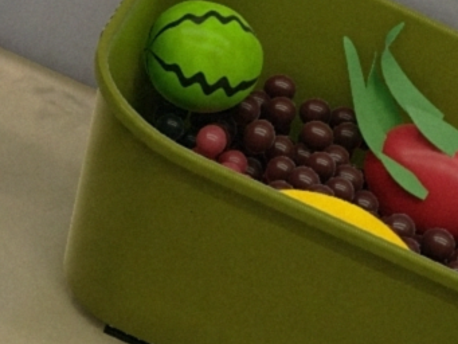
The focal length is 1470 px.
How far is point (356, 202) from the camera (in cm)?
95.7
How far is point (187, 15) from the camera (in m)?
0.94
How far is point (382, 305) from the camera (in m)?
0.83
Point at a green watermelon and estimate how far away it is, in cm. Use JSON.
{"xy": [180, 58], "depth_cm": 93.2}
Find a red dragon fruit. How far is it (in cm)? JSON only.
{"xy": [443, 179], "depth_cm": 95.5}
